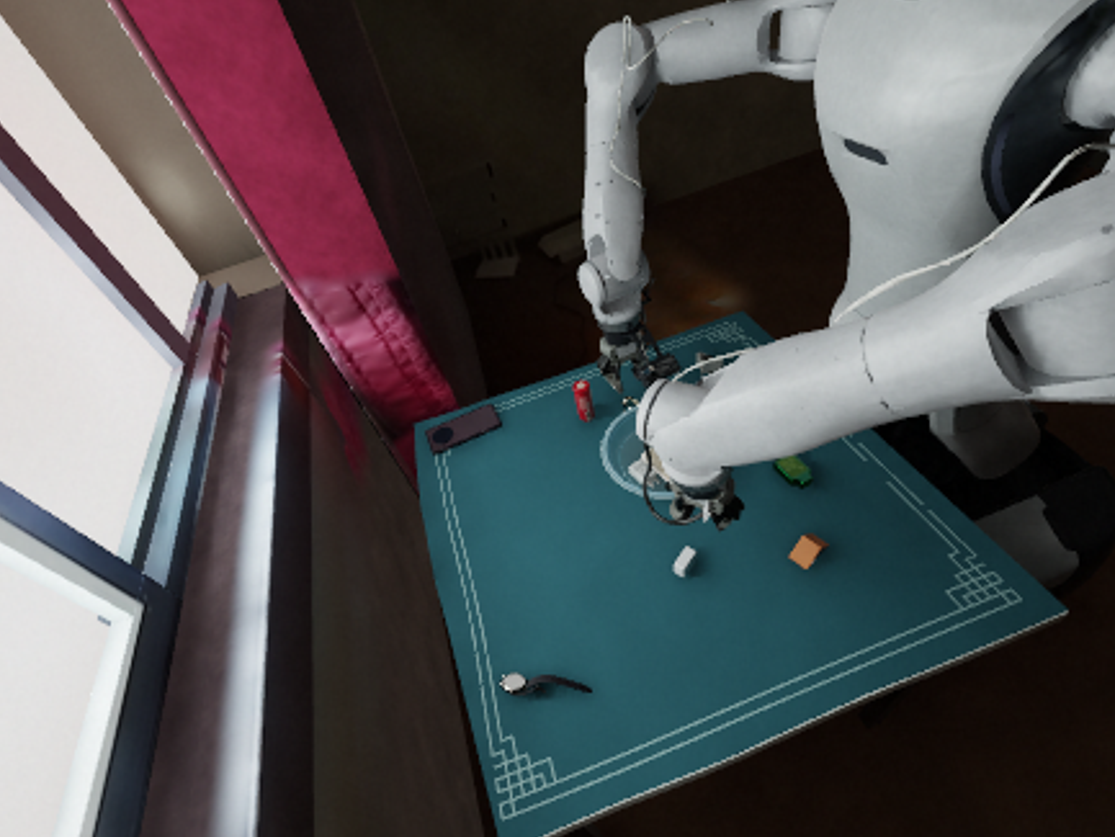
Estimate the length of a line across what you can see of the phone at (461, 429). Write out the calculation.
True span ~ 15.4 cm
Edges: (430, 443), (496, 414)
Span in the image = sqrt((496 - 430)**2 + (443 - 414)**2) = 72 px
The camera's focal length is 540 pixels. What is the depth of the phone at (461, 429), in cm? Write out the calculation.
Distance from the camera = focal length * true span / span in the image = 540 * 15.4 / 72 = 115.5 cm
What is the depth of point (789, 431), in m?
0.438
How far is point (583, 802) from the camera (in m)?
0.681
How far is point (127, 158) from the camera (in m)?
1.193
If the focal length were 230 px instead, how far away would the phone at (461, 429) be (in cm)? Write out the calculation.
Distance from the camera = focal length * true span / span in the image = 230 * 15.4 / 72 = 49.2 cm
